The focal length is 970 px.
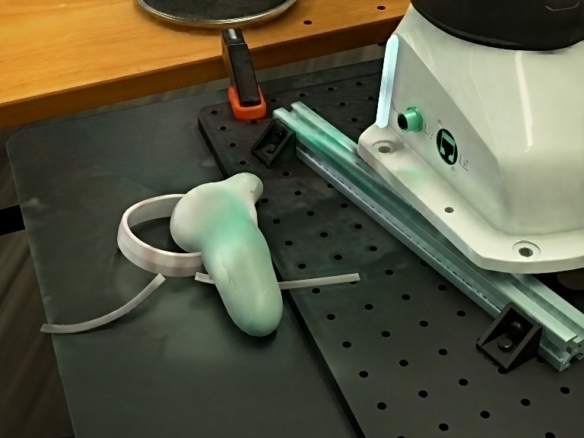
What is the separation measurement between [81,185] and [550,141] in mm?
356

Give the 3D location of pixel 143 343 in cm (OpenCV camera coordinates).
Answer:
(-9.2, 7.7, 60.3)

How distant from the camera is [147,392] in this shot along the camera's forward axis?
571 millimetres

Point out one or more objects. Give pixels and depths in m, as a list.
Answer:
- hand controller (202, 229): 0.631 m

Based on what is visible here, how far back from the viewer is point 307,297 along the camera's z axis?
614 mm

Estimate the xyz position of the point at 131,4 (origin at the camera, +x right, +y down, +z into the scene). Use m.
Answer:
(-0.160, -0.215, 0.972)

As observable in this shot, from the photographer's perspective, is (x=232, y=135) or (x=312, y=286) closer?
(x=312, y=286)

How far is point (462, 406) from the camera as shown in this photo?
54.2 centimetres

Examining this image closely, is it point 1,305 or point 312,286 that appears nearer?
point 312,286

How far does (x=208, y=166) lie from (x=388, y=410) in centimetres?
28.3

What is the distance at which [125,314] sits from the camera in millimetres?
611

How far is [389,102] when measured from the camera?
66.2 cm

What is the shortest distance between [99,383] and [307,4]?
518 mm

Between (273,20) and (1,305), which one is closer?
(273,20)

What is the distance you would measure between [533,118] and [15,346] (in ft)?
4.083

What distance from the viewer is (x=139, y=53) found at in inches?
35.11

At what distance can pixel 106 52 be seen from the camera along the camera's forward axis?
894 millimetres

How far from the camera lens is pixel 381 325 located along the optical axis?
594mm
